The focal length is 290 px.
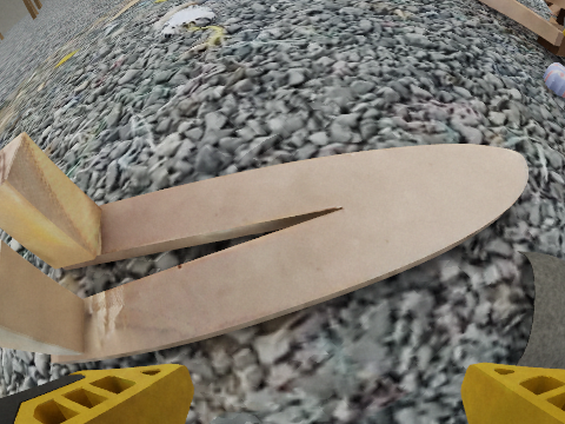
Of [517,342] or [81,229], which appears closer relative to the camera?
[517,342]

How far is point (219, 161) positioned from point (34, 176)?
6.07 inches

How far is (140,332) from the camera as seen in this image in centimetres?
17.2

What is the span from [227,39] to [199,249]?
305 mm

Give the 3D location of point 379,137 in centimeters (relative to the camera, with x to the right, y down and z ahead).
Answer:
(8.3, -6.5, 23.9)

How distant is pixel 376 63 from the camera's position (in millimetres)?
288

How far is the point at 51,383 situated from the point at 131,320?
5.26 inches

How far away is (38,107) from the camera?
42.3cm

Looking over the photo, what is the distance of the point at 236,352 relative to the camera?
0.176 m

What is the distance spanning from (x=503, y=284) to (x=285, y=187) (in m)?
0.174

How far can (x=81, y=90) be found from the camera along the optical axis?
1.280 ft

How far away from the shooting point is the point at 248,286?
0.579 ft

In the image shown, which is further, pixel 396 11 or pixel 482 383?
pixel 396 11

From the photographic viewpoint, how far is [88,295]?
0.692 ft

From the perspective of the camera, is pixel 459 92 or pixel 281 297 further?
pixel 459 92

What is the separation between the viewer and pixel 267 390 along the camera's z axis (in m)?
0.161

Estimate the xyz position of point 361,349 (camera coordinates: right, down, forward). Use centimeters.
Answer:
(4.9, 8.6, 16.5)
